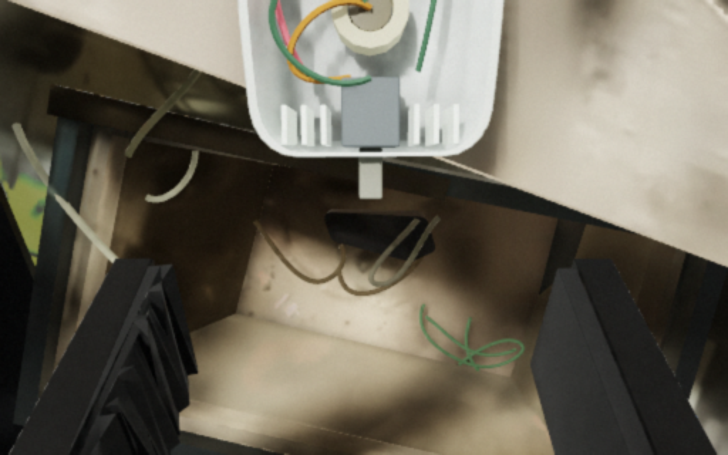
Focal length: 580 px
Operator: Length of the straight line joining the thin wire seen at 273,13 and the spot at pixel 86,388?
(A) 1.9 inches
(B) 6.9 inches
(C) 2.9 inches
(D) 4.5 inches
Robot: (C)
Operator: Length of the straight line joining the spot at pixel 616,351 and the spot at pixel 614,302?
(A) 0.9 inches
(B) 0.4 inches
Robot: (B)
Operator: Length of the straight line joining the spot at pixel 647,383 and the spot at pixel 444,344?
(A) 15.5 inches
(B) 23.7 inches
Robot: (B)
Operator: Length of the straight line joining the spot at pixel 572,417 and the spot at pixel 17,454?
(A) 2.1 inches
(B) 3.1 inches
(C) 4.6 inches
Robot: (B)
